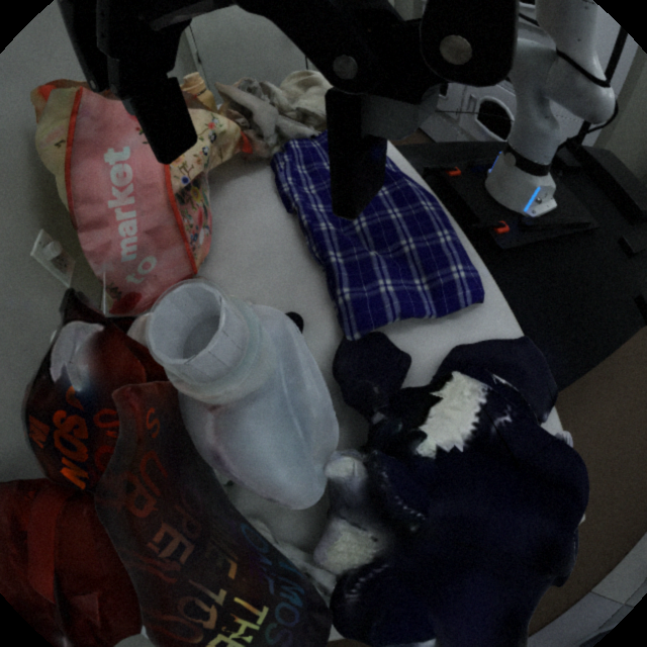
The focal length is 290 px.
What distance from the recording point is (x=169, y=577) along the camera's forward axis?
0.11m

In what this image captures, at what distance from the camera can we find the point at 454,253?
43.7cm

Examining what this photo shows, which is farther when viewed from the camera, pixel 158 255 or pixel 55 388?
pixel 158 255

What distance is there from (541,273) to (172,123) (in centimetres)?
68.2

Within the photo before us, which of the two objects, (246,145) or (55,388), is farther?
(246,145)

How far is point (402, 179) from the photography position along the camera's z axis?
51.4cm

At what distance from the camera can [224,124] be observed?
0.44 metres

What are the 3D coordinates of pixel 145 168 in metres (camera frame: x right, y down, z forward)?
(-0.269, -0.234, 0.336)

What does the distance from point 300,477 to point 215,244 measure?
1.613ft

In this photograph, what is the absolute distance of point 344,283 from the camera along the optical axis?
16.75 inches

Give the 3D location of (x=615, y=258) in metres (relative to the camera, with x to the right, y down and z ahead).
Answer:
(0.835, -0.187, 0.514)

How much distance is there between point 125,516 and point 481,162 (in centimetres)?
91.9

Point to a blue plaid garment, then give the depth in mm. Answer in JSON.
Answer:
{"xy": [380, 254], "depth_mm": 466}

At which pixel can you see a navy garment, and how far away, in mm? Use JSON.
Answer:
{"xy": [450, 503], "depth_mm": 208}

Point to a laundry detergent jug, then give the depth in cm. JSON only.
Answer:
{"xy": [288, 429], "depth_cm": 15.9}

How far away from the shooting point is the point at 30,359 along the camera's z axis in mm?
277

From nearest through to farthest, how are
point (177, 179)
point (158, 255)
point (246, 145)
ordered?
1. point (177, 179)
2. point (158, 255)
3. point (246, 145)

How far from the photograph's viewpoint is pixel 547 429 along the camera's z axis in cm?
34.1

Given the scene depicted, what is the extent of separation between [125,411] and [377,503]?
222 millimetres

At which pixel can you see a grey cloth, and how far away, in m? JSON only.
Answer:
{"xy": [271, 124], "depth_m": 0.522}

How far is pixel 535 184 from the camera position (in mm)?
469
